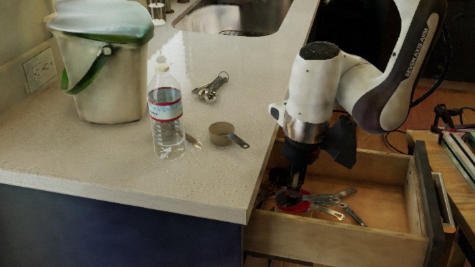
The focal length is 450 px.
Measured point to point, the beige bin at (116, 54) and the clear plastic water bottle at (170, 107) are 0.188 m apart.
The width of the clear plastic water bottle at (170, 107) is 0.062 m.
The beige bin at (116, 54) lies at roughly 0.927 m from the camera.
